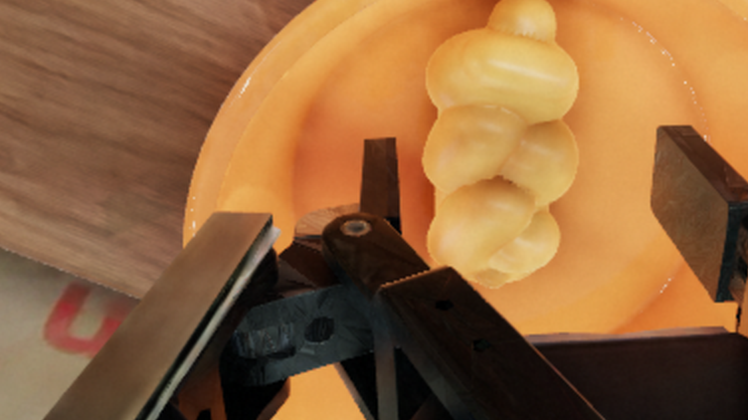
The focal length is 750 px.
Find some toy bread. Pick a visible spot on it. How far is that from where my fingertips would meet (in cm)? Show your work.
Where the fingertips would meet: pixel (522, 162), depth ≈ 17.3 cm
Toy bread: pixel (516, 78), depth ≈ 17.7 cm
Ahead = object depth - fingertip depth = 17.7 - 17.3 = 0.4 cm
Right of the fingertips ≈ -0.1 cm
Down from the fingertips ≈ -2.0 cm
Total distance = √(ahead² + right² + down²) = √(0.4² + (-0.1)² + (-2.0)²) = 2.0 cm
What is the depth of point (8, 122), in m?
0.202
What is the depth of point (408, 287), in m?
0.099
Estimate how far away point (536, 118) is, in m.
0.184
